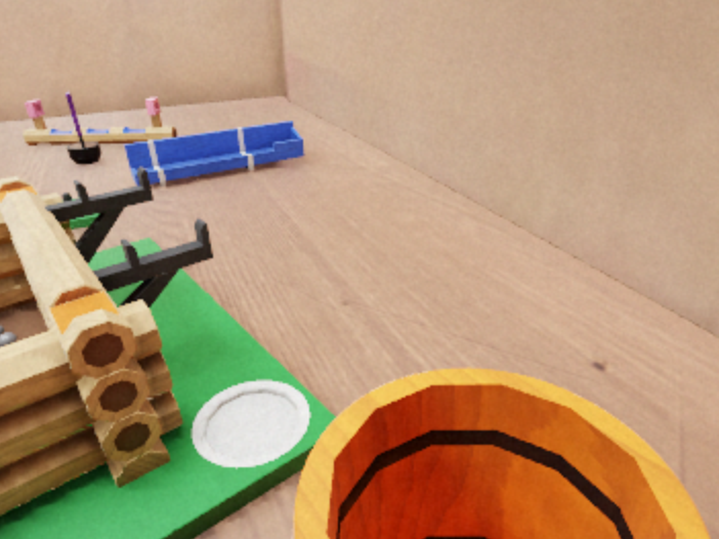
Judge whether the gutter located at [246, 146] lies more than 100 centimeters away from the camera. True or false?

False.

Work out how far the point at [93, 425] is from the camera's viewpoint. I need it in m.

The camera is 0.185 meters from the point at [93, 425].

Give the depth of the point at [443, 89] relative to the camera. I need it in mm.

Roughly 472 millimeters.

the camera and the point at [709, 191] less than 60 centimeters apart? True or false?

True.

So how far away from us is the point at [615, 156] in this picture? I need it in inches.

Estimated at 12.4 inches.

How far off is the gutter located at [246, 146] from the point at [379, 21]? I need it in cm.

About 20.5 centimeters, straight-line.

